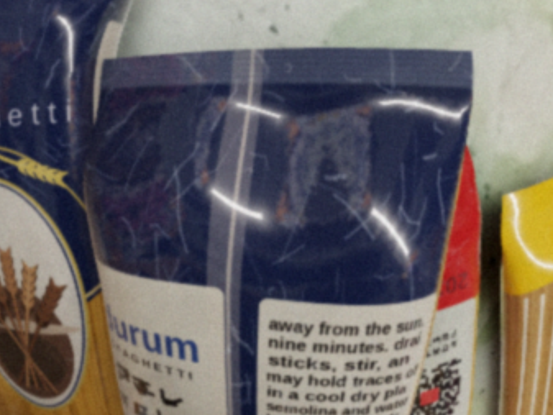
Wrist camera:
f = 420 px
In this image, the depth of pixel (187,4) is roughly 10.1 centimetres.
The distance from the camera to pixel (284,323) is 7.3 centimetres.
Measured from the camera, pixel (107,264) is 8.0 centimetres away.
